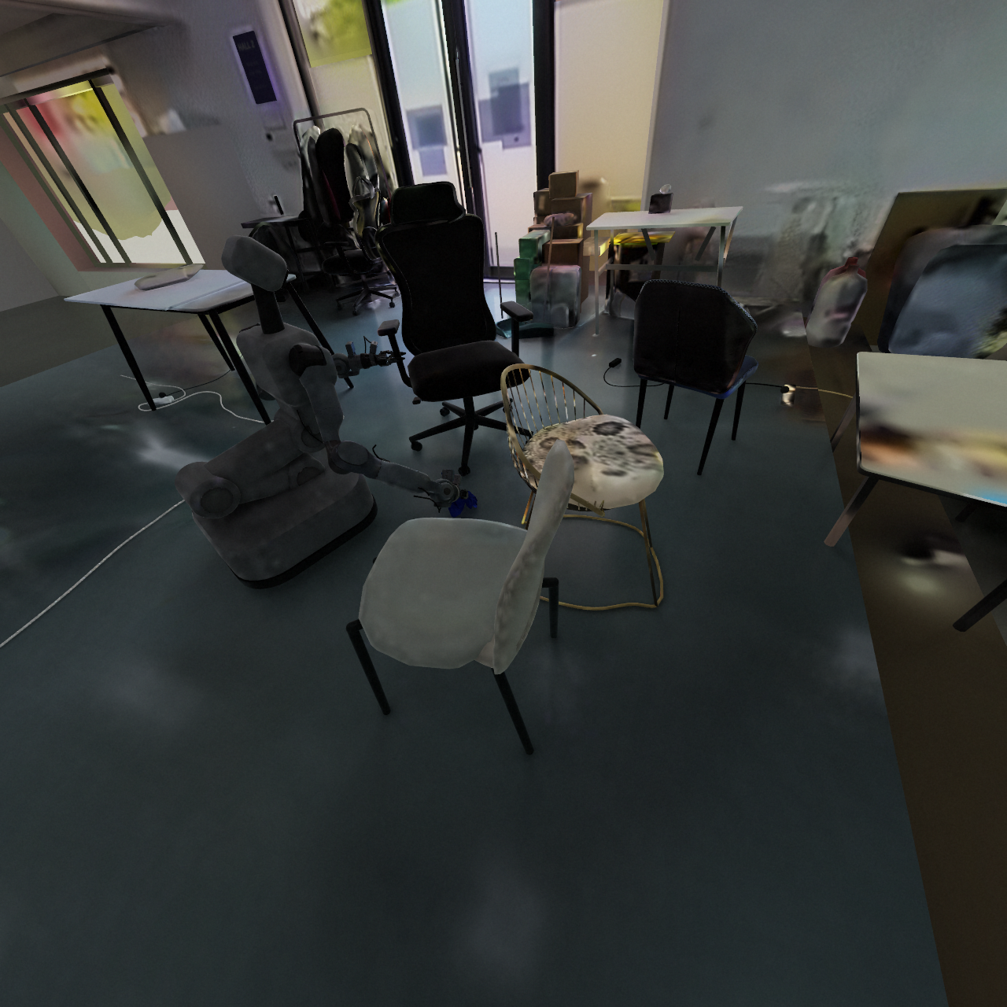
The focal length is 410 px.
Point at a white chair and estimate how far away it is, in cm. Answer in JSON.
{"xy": [452, 610], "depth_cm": 91.5}
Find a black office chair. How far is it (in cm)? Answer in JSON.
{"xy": [455, 368], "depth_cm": 183.2}
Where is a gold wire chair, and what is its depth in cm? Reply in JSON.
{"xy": [517, 448], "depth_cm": 108.4}
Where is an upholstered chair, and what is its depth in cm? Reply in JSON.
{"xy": [713, 349], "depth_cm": 145.0}
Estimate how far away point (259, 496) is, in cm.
156.4
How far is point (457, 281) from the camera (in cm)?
202.1
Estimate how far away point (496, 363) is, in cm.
183.8
